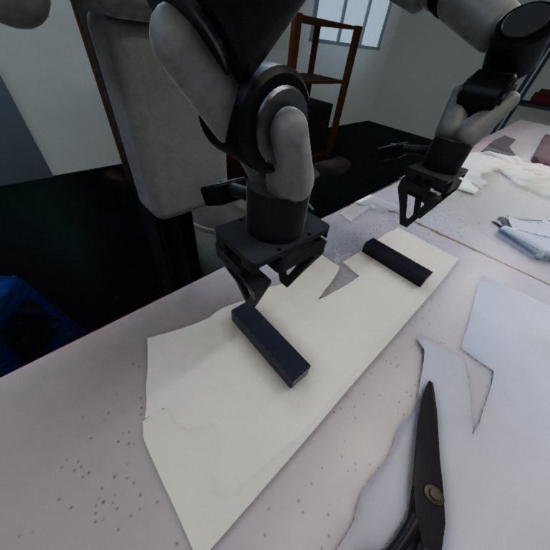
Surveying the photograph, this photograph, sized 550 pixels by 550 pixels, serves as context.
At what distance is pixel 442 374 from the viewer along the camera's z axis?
0.38 metres

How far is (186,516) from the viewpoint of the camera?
242 mm

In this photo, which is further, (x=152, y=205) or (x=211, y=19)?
(x=152, y=205)

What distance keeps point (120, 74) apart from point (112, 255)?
5.079 feet

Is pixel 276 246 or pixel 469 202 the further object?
pixel 469 202

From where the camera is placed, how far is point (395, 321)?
1.455 ft

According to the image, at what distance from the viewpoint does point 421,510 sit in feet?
0.83

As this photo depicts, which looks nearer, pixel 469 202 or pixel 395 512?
pixel 395 512

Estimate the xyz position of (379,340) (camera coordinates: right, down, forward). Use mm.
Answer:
(174, 108, 411)

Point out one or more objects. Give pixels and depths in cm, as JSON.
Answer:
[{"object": "black bar", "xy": [287, 354], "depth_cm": 34.6}, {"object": "blue plastic furniture", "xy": [10, 291], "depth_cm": 83.9}, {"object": "black scissors", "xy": [419, 526], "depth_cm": 24.4}, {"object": "cream sheet", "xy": [190, 485], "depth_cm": 25.9}]

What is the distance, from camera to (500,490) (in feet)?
0.92

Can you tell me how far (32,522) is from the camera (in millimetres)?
231

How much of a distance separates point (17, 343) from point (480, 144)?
2.67 meters

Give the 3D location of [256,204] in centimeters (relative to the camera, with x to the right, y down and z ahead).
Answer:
(-1.6, -5.8, 20.6)

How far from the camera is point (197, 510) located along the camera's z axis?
0.807 ft

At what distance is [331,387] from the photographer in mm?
346

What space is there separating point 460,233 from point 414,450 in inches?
24.36

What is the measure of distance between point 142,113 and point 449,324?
2.009 feet
